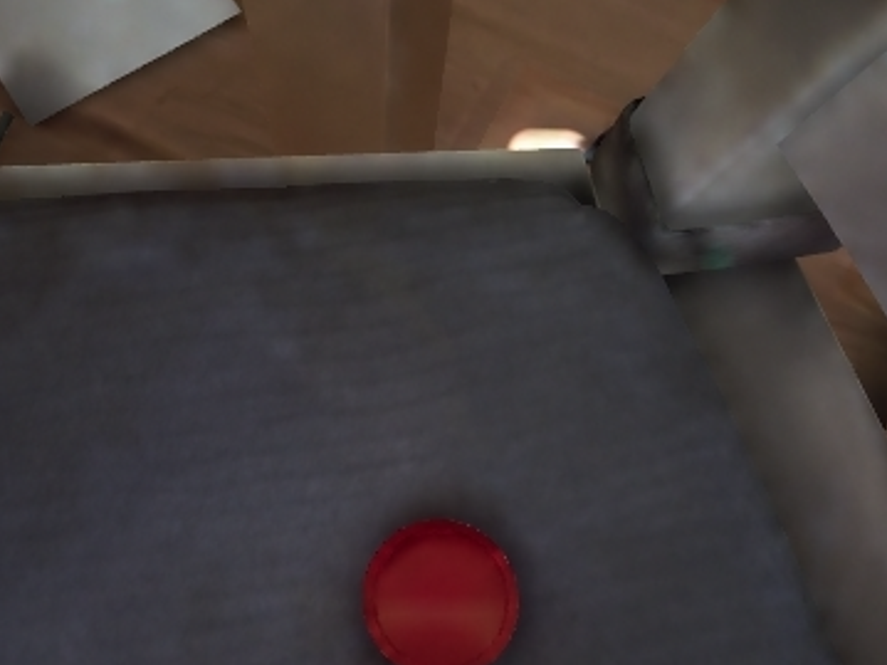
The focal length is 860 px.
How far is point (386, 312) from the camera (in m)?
0.201
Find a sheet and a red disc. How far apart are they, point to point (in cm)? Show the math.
Sheet: pixel (77, 23), depth ≈ 76.7 cm
Red disc: pixel (445, 614), depth ≈ 18.3 cm
Offset in the image plane ≈ 44.0 cm
Depth offset = 76.7 − 18.3 = 58.4 cm
Total distance = √(offset in the image plane² + depth offset²) = √(44.0² + 58.4²) = 73.1 cm
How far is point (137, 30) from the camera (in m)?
0.767
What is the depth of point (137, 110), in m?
0.763
